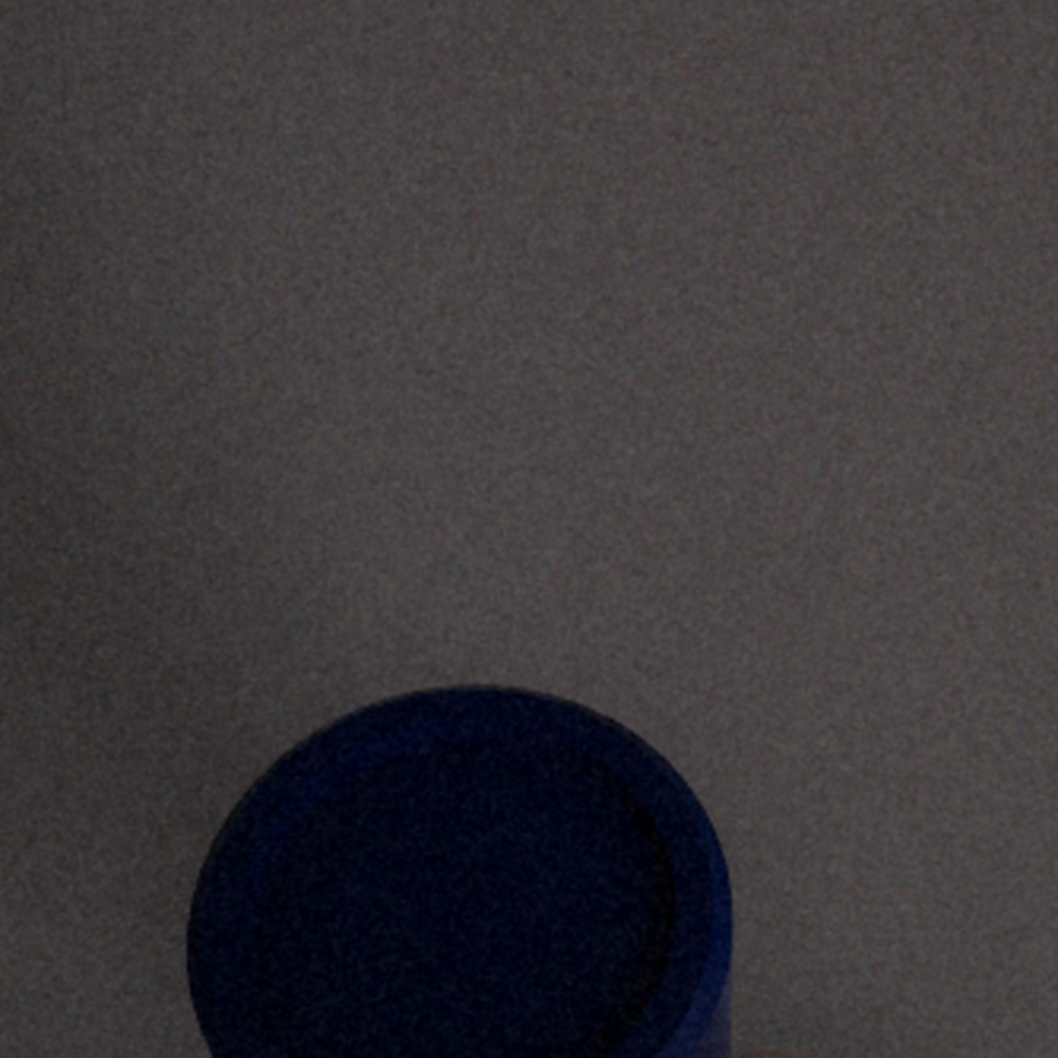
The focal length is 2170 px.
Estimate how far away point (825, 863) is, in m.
0.127
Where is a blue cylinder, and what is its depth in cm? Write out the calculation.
Position in the image: (451, 974)
Endpoints: (197, 1013), (731, 1013)
Span in pixels = 731 - 197 = 534 px
Actual span ≈ 1.6 cm
Depth = focal length × actual span / span in pixels = 2170 × 1.6 / 534 = 6.5 cm
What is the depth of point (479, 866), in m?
0.067
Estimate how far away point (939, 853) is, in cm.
12.7
